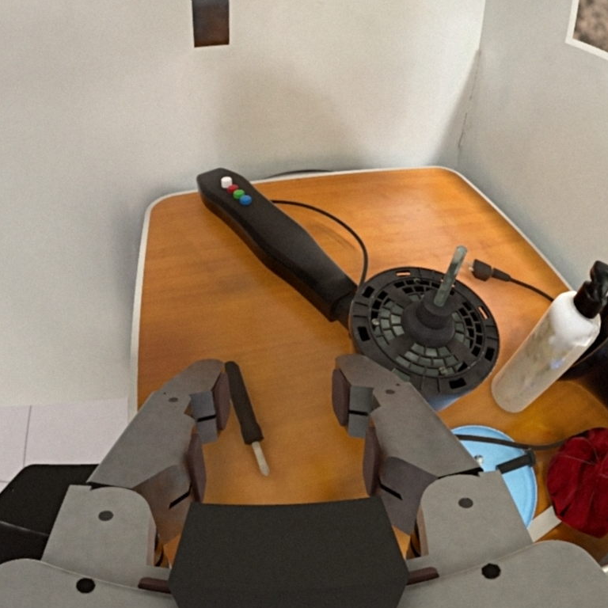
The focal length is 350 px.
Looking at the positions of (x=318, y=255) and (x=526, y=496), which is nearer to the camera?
(x=526, y=496)

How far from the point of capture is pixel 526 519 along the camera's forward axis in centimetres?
22.7

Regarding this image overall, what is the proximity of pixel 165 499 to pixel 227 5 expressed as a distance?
13.50 inches

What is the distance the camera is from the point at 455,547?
0.071 meters

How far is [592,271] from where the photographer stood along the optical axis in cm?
19.3

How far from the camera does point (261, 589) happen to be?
0.043 metres

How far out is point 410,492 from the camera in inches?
4.40

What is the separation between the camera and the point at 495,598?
5.1 cm

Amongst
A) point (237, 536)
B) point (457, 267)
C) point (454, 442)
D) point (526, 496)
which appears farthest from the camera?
point (526, 496)

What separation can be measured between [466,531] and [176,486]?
0.098m

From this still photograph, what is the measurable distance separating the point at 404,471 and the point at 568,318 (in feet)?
0.650

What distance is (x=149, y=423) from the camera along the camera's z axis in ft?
0.442

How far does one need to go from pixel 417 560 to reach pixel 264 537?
1.75 inches

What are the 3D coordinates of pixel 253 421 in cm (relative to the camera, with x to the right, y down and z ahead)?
(-4.1, 10.0, 28.1)

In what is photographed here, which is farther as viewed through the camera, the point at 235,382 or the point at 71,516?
the point at 235,382

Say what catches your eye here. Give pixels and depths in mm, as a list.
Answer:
- white spray bottle [549,340]: 233 mm
- red cloth [606,474]: 209 mm
- black handled screwdriver [237,390]: 296 mm
- black fan motor assembly [417,341]: 252 mm

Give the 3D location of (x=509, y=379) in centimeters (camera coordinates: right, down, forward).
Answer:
(19.4, 7.5, 28.6)

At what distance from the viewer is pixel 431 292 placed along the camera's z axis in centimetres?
25.2
